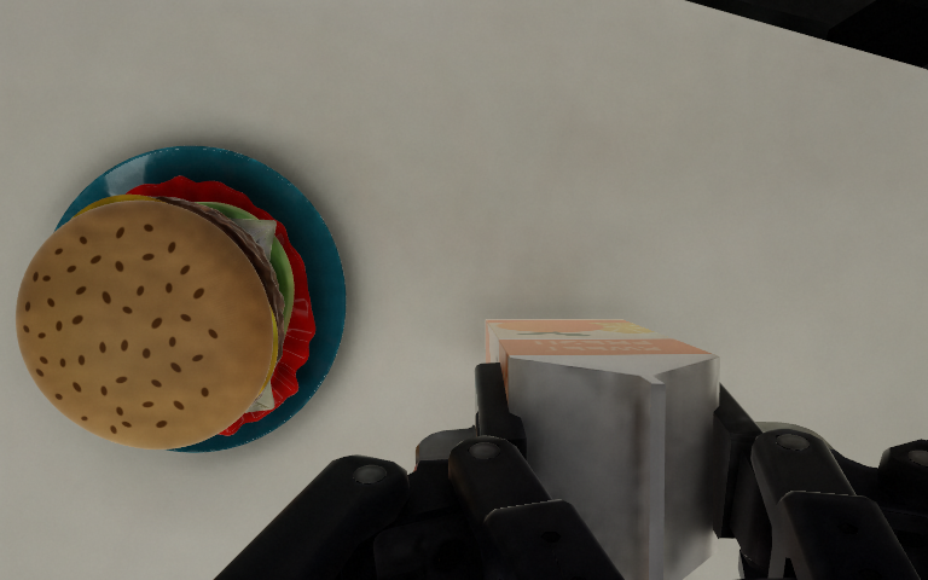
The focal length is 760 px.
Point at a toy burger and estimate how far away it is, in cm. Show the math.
Position in the image: (129, 294)
Opposite edges: (20, 351), (306, 279)
Span in the image = √((306 − 20)² + (351 − 279)²) = 295 px
Physical span ≈ 7.8 cm
Distance = focal length × physical span ÷ span in the image = 760 × 7.8 ÷ 295 = 20.1 cm
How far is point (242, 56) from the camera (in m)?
0.250
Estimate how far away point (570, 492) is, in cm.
13.1
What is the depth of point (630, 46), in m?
0.249
